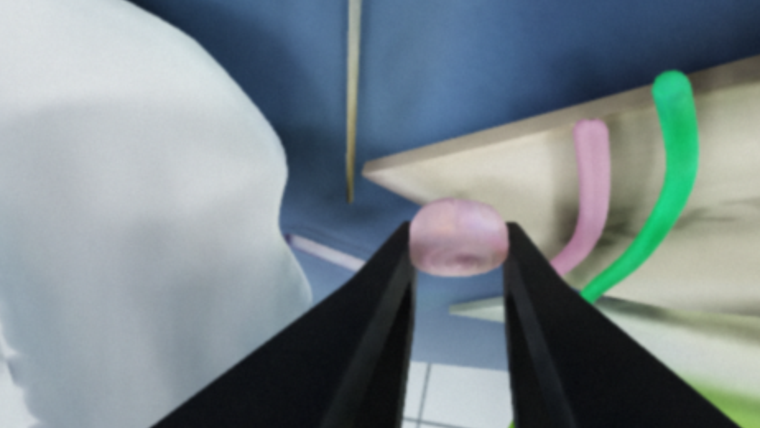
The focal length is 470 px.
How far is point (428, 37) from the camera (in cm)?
9.2
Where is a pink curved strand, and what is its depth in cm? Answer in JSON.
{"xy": [586, 130], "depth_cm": 8.8}
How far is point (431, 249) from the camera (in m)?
0.10
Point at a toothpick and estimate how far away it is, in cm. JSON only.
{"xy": [356, 38], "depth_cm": 9.2}
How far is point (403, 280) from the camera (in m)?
0.10
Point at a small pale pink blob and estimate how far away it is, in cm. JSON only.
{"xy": [466, 227], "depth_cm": 9.8}
